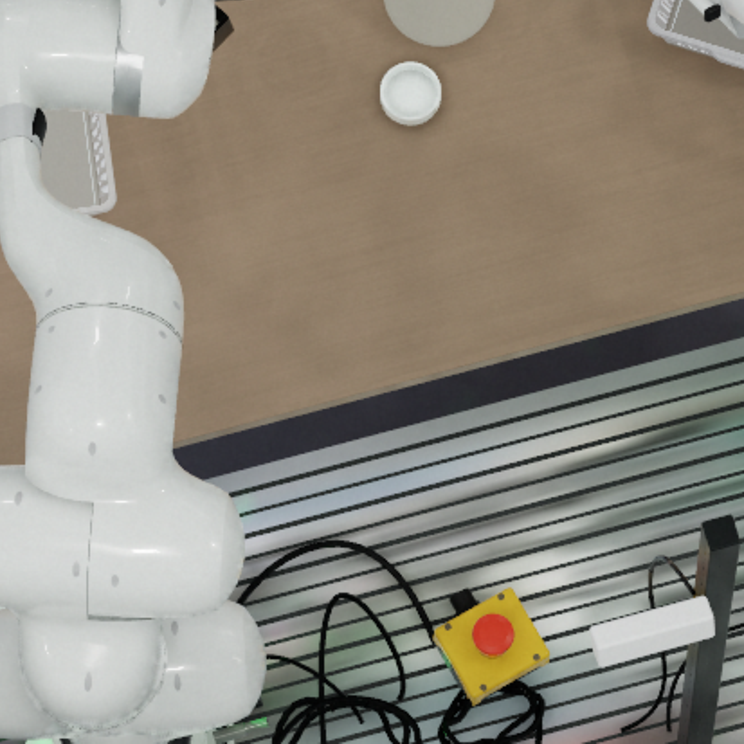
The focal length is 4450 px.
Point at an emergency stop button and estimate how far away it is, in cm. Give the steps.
Pixel: (480, 649)
Endpoints: (445, 661), (527, 613)
Size in pixels = sqrt((527 - 445)^2 + (661 - 613)^2) = 95 px
Real size: about 8.4 cm
Depth = focal length * real size / size in pixels = 4450 * 8.4 / 95 = 393.5 cm
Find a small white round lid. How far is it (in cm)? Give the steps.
Pixel: (415, 99)
Endpoints: (389, 72), (432, 115)
Size in pixels = sqrt((432 - 389)^2 + (115 - 72)^2) = 61 px
Real size: about 5.7 cm
Depth = focal length * real size / size in pixels = 4450 * 5.7 / 61 = 415.8 cm
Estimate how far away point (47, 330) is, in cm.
329.4
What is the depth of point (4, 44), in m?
3.416
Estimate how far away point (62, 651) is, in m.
3.335
